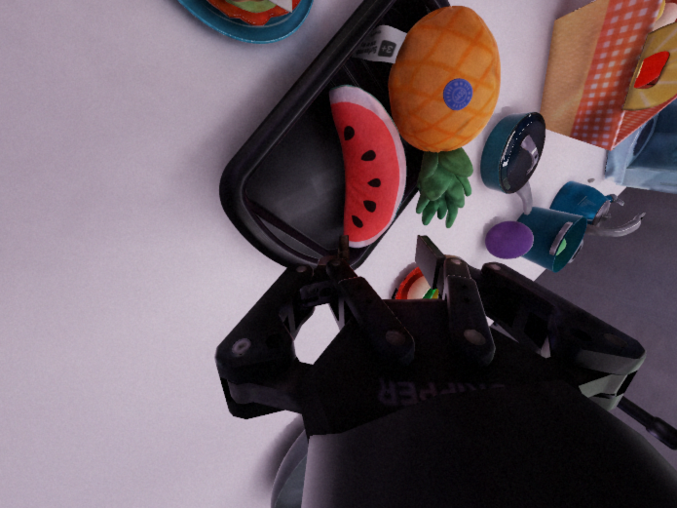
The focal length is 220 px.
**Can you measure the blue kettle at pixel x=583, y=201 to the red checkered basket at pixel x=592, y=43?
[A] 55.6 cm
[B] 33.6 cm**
B

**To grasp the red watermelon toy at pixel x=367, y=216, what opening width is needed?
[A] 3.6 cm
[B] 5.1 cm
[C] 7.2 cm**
B

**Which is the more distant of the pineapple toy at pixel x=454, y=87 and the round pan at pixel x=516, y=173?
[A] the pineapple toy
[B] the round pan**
B

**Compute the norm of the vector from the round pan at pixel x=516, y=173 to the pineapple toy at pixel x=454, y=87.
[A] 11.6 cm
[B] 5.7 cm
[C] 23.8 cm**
C

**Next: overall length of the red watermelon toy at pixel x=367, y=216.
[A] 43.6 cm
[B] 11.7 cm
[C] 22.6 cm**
B

